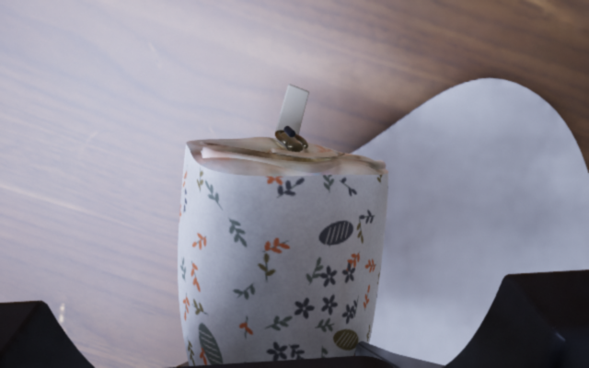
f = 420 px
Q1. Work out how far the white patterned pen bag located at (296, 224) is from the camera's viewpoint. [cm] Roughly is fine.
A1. Approx. 11 cm.

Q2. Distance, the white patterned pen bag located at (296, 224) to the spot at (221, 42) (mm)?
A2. Approx. 124 mm.

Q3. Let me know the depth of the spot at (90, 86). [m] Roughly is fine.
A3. Approx. 0.21 m.

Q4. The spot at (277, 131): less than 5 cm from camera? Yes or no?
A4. No.

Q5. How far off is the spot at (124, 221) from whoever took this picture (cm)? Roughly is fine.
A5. Approx. 23 cm.

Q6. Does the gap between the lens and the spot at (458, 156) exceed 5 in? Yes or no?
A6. Yes.

